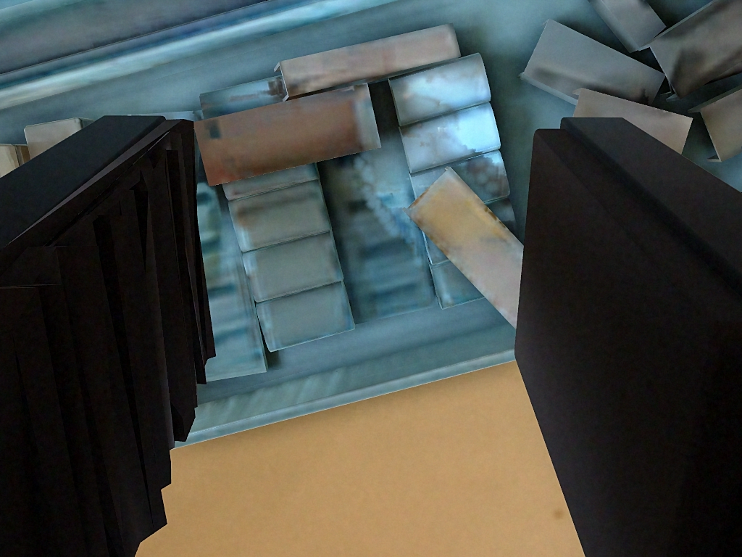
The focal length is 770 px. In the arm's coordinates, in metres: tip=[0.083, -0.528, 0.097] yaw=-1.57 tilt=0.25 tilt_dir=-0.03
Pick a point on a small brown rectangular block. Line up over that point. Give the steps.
Small brown rectangular block: pixel (343, 130)
Where the gripper would land: (362, 205)
Offset right in the image ≈ -0.004 m
Offset up in the image ≈ 0.015 m
Image right, in the arm's axes = (cos(yaw), sin(yaw)) = (cos(-1.57), sin(-1.57)) = (0.001, -1.000)
Image up, in the arm's axes = (-sin(yaw), cos(yaw)) = (1.000, 0.001)
Move = offset right × image right + offset up × image up = -0.004 × (0.001, -1.000) + 0.015 × (1.000, 0.001) = (0.015, 0.004) m
New position = tip + move = (0.083, -0.528) + (0.015, 0.004) = (0.098, -0.524) m
Distance to move = √(0.015² + 0.004²) = 0.016 m
Lined up to begin with (within 0.02 m)? 0.016 < 0.02, so yes
